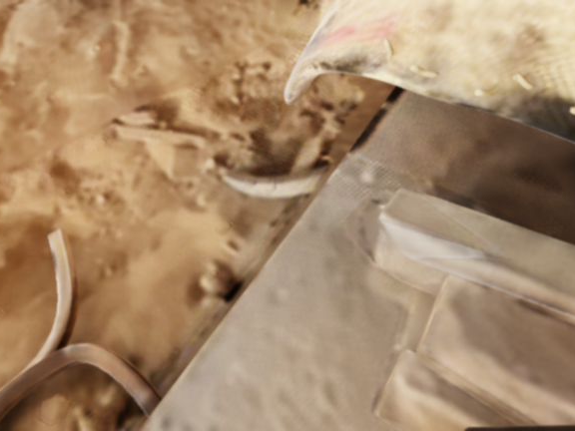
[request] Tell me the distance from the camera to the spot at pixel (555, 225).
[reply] Approx. 0.221m.
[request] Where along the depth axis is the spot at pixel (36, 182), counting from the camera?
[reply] Approx. 0.354m.
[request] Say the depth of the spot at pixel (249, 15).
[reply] Approx. 0.405m.
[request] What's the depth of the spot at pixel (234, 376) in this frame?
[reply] Approx. 0.201m.
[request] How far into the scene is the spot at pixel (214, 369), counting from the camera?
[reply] Approx. 0.203m.
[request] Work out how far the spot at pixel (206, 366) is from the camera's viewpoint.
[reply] Approx. 0.204m.
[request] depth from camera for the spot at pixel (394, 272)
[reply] Approx. 0.213m.
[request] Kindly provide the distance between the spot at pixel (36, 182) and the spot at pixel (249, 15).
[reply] Approx. 0.195m.
